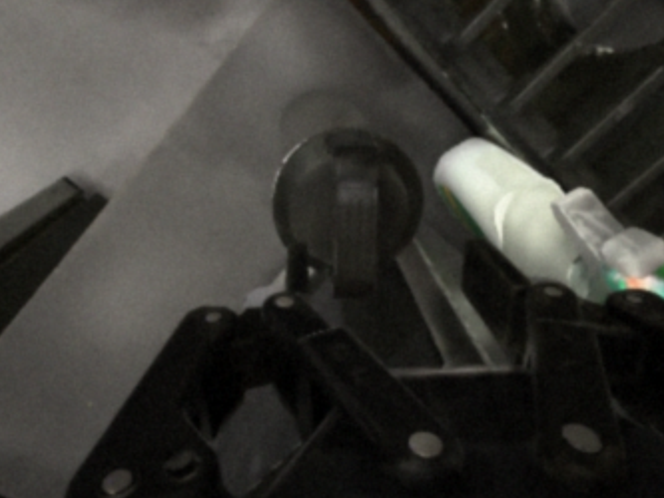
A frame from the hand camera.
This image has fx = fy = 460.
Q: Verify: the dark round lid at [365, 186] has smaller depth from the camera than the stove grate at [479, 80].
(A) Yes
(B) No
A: A
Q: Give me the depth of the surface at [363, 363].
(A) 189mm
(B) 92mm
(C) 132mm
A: B
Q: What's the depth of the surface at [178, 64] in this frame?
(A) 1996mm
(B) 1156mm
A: B
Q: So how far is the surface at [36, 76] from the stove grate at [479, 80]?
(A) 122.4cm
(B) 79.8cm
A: A
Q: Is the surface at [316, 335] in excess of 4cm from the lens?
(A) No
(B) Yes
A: B
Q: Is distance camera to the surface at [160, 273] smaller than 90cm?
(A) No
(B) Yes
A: B
